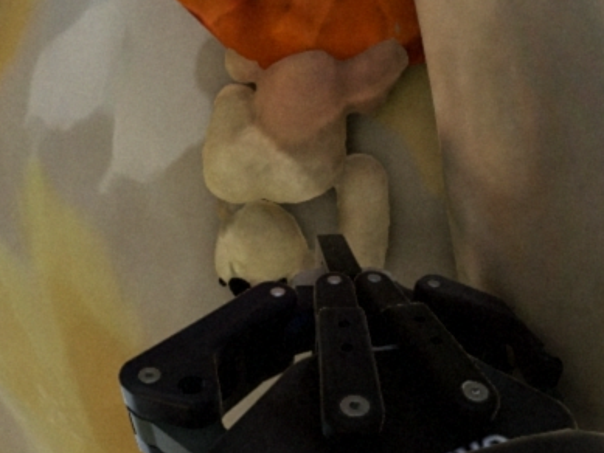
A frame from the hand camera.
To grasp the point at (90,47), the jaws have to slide left.
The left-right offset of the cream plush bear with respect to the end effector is 8 mm to the left.
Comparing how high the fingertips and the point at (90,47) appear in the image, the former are lower.
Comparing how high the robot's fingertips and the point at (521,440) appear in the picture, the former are higher.
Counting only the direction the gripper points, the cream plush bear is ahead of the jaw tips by 43 mm.
